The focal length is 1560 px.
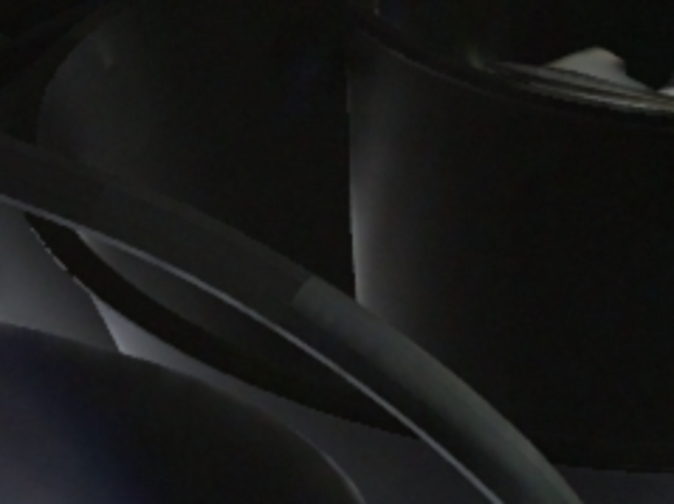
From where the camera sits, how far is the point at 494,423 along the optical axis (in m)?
0.245

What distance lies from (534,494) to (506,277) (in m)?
0.100

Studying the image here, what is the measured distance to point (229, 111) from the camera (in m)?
0.479

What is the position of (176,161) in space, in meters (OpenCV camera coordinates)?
(-0.047, -0.027, 0.461)

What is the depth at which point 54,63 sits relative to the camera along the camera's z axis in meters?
0.409

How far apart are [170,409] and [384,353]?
0.126ft

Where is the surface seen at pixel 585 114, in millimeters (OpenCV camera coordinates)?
(48, -27, 307)

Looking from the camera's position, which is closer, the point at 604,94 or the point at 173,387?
the point at 173,387

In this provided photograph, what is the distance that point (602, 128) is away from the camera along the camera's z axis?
312 mm

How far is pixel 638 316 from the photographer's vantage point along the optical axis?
33.6 cm

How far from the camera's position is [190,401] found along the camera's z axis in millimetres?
222

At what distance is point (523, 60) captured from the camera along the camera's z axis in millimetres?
454

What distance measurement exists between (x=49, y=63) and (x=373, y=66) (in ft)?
0.343

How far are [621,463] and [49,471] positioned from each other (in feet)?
0.383

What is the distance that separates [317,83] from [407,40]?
0.170 metres

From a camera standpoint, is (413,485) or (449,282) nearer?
(413,485)

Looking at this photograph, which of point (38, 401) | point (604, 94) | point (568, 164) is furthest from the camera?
point (568, 164)

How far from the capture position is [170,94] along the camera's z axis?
1.508ft

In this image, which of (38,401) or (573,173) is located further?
(573,173)

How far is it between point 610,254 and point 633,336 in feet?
0.070

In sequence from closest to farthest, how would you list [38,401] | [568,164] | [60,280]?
[38,401] < [568,164] < [60,280]

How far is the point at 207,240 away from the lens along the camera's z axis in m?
0.246

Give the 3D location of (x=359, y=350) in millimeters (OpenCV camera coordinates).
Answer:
(3, 15, 240)
